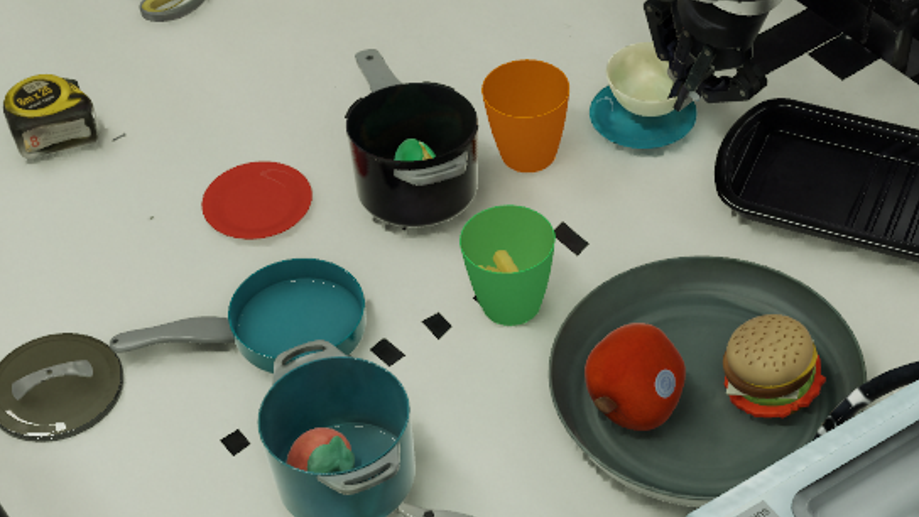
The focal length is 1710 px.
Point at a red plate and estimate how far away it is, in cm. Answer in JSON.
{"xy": [250, 190], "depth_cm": 154.1}
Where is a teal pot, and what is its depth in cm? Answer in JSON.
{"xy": [309, 384], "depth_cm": 132.2}
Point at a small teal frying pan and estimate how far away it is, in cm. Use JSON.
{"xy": [291, 320], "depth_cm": 143.9}
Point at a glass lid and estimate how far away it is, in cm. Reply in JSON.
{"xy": [38, 375], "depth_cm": 138.2}
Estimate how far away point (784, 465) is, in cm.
108.4
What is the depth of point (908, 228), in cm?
149.0
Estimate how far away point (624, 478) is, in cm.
128.3
